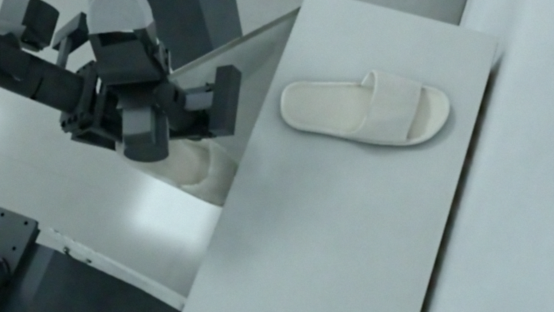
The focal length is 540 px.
**Question:** How wide is the white slipper located at (414, 121) where the fingers would close on it?
**Answer:** To grasp the white slipper located at (414, 121), the gripper must open about 10.6 cm.

**Question:** The length of the white slipper located at (414, 121) is what?
**Answer:** A ruler laid along the white slipper located at (414, 121) would read about 24.9 cm.

